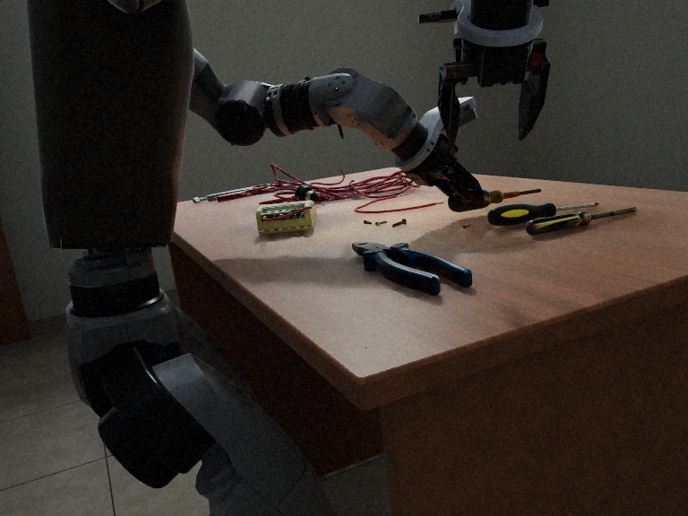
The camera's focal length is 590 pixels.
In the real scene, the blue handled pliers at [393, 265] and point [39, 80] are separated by 338 mm, point to point.
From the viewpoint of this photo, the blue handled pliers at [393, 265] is 525 mm away.
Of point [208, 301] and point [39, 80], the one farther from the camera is point [208, 301].
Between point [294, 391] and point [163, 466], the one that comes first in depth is point [163, 466].
